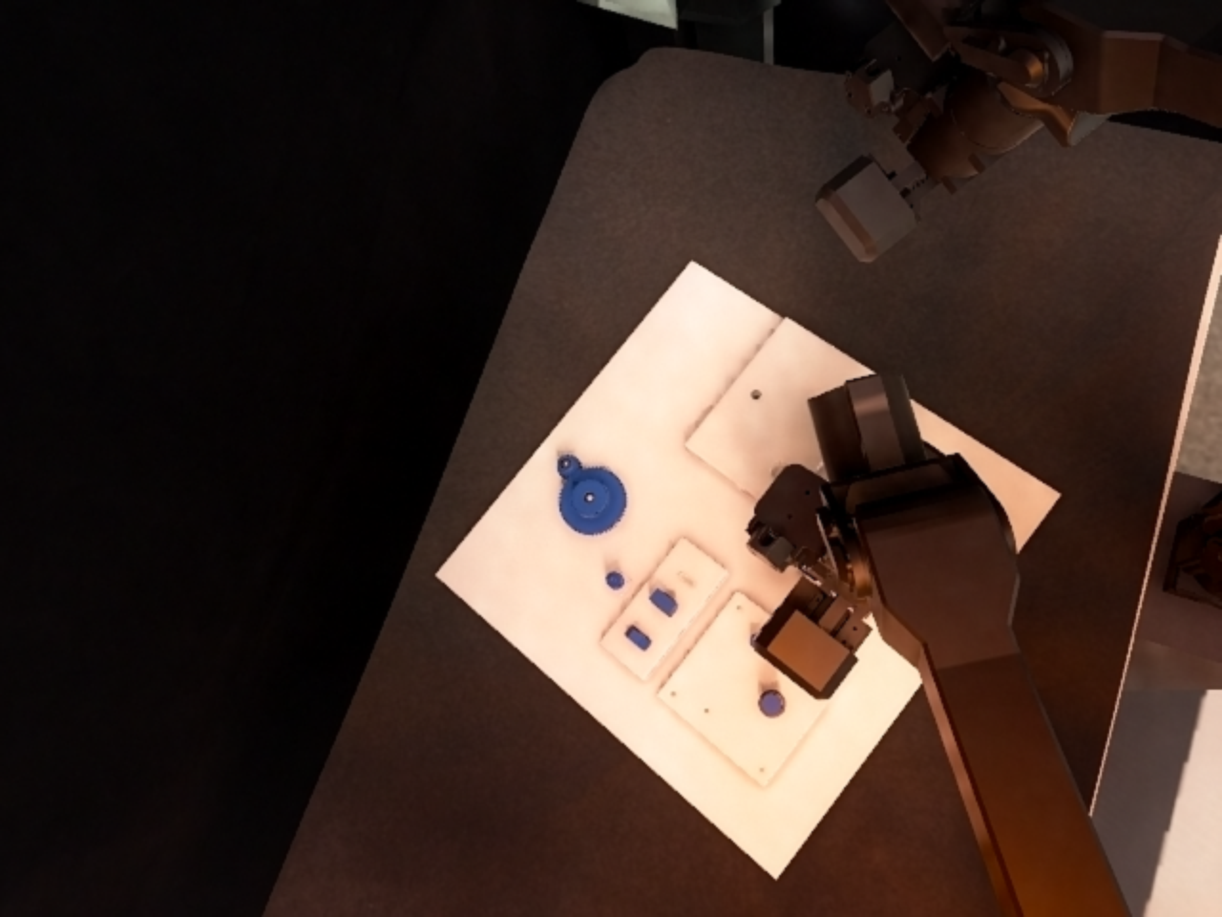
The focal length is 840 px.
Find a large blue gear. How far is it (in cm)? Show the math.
Pixel: (581, 512)
Edges: (561, 517), (624, 485)
Size in pixels = sqrt((624 - 561)^2 + (517 - 485)^2) = 71 px
Real size: about 6.3 cm
Distance from the camera = focal length * real size / size in pixels = 840 * 6.3 / 71 = 74.5 cm
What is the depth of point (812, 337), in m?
0.75
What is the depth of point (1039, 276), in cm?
74.4
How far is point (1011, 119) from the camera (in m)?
0.47
